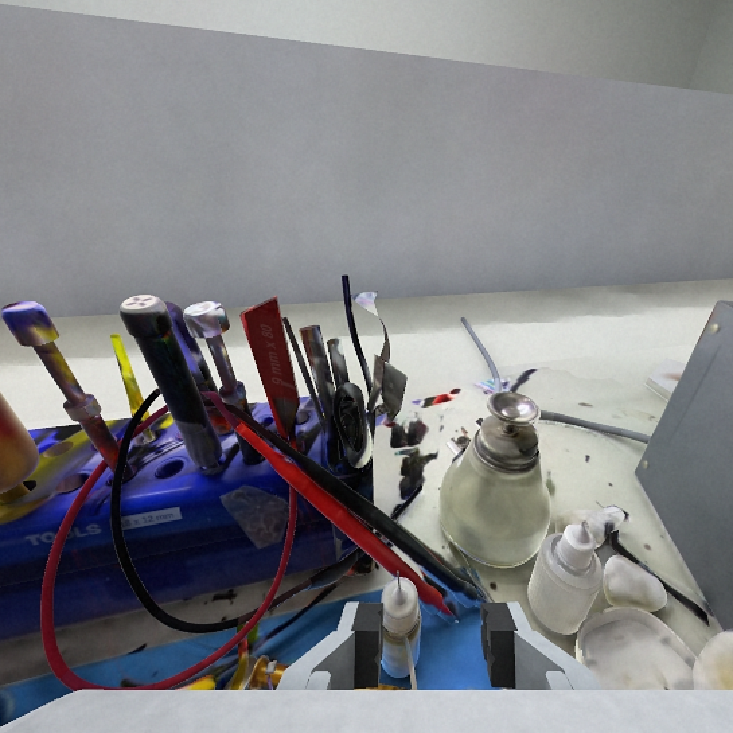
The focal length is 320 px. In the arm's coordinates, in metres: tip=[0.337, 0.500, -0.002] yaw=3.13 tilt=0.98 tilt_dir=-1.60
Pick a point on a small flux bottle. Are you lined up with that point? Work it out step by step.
Small flux bottle: pixel (402, 654)
Going straight down, the gripper lands at: (424, 692)
Offset right in the image ≈ -0.011 m
Offset up in the image ≈ 0.008 m
Image right, in the arm's axes = (cos(yaw), sin(yaw)) = (cos(3.13), sin(3.13)) = (-1.000, 0.012)
Image up, in the arm's axes = (-sin(yaw), cos(yaw)) = (-0.012, -1.000)
Move = offset right × image right + offset up × image up = -0.011 × (-1.000, 0.012) + 0.008 × (-0.012, -1.000) = (0.011, -0.008) m
New position = tip + move = (0.337, 0.500) + (0.011, -0.008) = (0.348, 0.492) m
Length of the move = √(0.011² + (-0.008)²) = 0.014 m
Lined up (within 0.02 m)? 0.014 < 0.02, so yes
